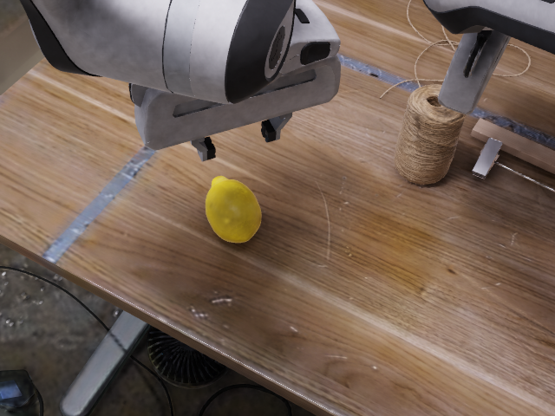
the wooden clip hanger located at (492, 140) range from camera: 87.6 centimeters
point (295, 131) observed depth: 91.0 centimeters
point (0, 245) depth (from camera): 180.1 centimeters
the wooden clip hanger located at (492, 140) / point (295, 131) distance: 24.7 centimeters
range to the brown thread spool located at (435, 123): 78.6 centimeters
